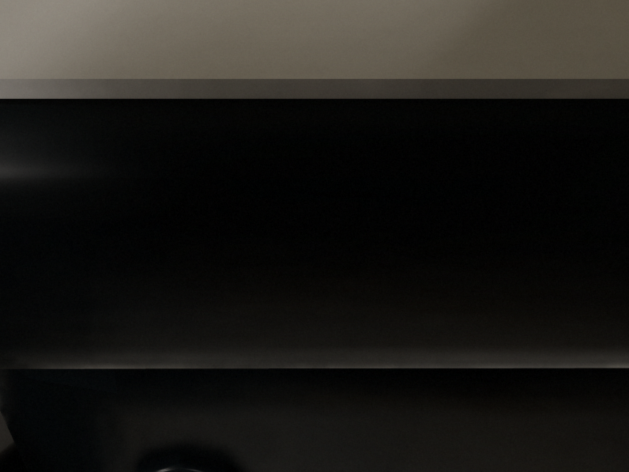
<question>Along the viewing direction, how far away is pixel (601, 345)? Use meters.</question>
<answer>Pixel (601, 345) is at a depth of 0.042 m.</answer>
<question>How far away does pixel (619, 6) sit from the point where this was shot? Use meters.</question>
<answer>In camera coordinates, pixel (619, 6) has a depth of 0.039 m.</answer>
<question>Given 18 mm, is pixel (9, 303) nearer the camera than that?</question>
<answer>No</answer>
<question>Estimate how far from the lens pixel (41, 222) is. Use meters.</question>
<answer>Measured from the camera, pixel (41, 222) is 0.037 m away.</answer>
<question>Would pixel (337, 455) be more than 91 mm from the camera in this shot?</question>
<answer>No</answer>
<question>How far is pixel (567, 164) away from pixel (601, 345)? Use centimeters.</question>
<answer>A straight line from pixel (567, 164) to pixel (601, 345) would be 1.1 cm long.</answer>
